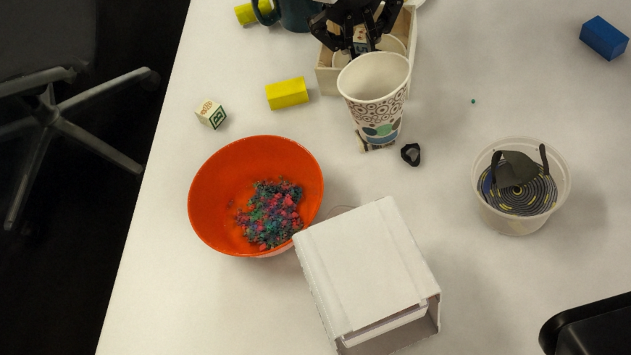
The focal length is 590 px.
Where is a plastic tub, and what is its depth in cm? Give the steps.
Location: (563, 173)
Endpoints: (481, 217), (552, 146)
Apparent size = √((552 − 481)² + (217 − 146)²) = 100 px
Actual size ≈ 12.0 cm
Depth = focal length × actual size / apparent size = 590 × 12.0 / 100 = 70.8 cm
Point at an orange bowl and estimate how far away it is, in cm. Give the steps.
Location: (216, 195)
Endpoints: (214, 249), (295, 142)
Apparent size = √((295 − 214)² + (249 − 142)²) = 134 px
Actual size ≈ 17.5 cm
Depth = focal length × actual size / apparent size = 590 × 17.5 / 134 = 77.1 cm
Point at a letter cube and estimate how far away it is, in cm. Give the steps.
Location: (203, 112)
Endpoints: (199, 104), (221, 122)
Apparent size = √((221 − 199)² + (122 − 104)²) = 28 px
Actual size ≈ 4.2 cm
Depth = focal length × actual size / apparent size = 590 × 4.2 / 28 = 88.5 cm
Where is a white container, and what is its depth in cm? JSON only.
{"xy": [381, 264], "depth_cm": 59.6}
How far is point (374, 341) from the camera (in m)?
0.692
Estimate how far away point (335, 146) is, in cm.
84.9
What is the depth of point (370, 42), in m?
0.850
